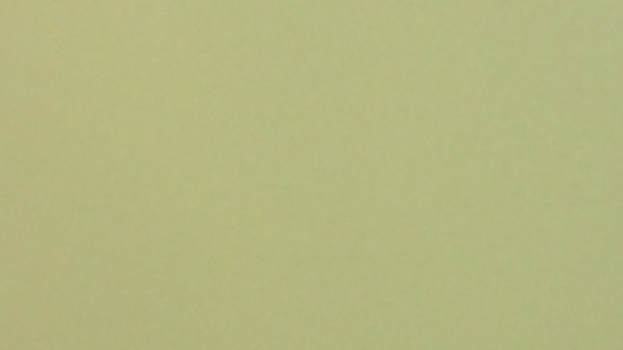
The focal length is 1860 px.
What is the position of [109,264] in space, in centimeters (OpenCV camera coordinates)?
(-10.0, 4.4, 93.5)

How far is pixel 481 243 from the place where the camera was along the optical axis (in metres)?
0.90

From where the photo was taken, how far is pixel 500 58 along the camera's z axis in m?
0.86

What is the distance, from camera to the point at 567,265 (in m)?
0.90

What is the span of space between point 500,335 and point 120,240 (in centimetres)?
19.4

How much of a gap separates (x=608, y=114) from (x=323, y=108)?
0.444 feet

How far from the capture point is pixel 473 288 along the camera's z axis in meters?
0.91

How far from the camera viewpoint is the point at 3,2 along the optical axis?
0.89 meters

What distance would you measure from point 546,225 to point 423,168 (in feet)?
0.21

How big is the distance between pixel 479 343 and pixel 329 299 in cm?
7.7

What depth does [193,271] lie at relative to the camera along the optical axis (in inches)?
36.58

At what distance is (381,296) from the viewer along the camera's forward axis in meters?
0.92

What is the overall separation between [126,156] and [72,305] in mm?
87

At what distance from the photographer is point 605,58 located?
0.86 meters

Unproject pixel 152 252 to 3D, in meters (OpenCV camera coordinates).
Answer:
(-0.078, 0.038, 0.929)

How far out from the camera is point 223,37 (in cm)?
88.1

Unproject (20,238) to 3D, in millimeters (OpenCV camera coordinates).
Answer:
(-144, 31, 939)
